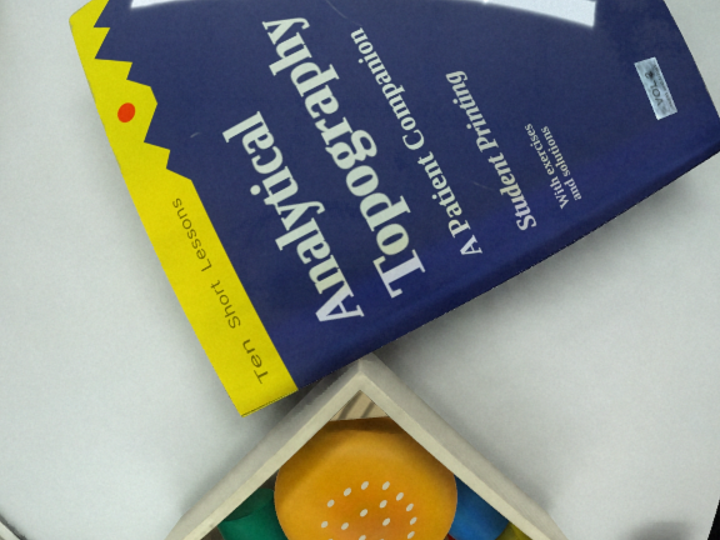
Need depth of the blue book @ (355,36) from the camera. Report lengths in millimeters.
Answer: It's roughly 157 millimeters from the lens.
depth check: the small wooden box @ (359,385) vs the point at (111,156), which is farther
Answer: The point at (111,156) is farther.
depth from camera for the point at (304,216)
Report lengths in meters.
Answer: Maybe 0.161 meters.
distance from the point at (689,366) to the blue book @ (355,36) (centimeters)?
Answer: Around 22.9 centimeters.
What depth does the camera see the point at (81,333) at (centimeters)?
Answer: 20.5 centimeters.
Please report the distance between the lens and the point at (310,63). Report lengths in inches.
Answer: The depth is 6.2 inches.
